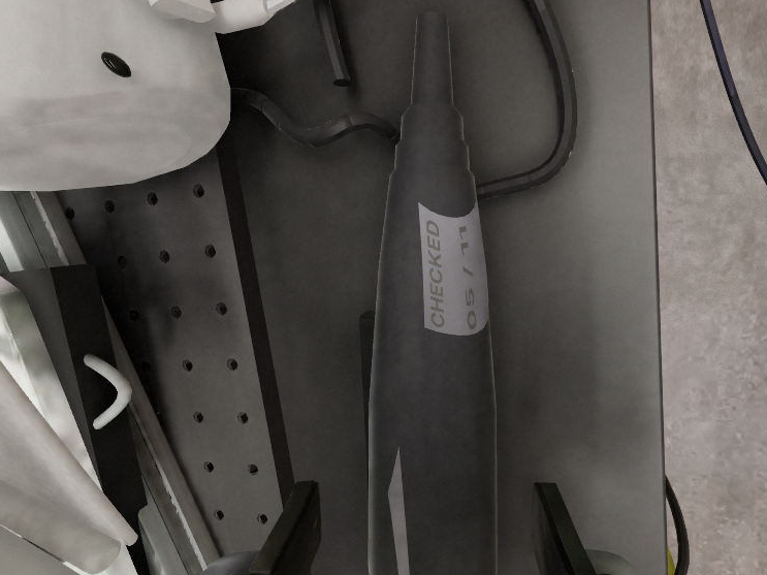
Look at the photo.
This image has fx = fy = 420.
from the fingertips, is the surface at (194,484) under 4.1 inches away
a. No b. Yes
a
So is the surface at (352,476) left of the fingers, or right of them?
a. right b. left
b
does the gripper need to shift right to line up with the surface at (633,67)
a. No b. Yes
b
Looking through the gripper camera, what's the vertical distance between the gripper's aim line and the surface at (633,67)?
a. 5.6 inches down b. 5.6 inches up
b
How far ahead of the fingertips is the surface at (352,476), measured along the gripper's pointing direction?
a. 3.5 inches b. 1.9 inches c. 0.6 inches d. 1.0 inches
b
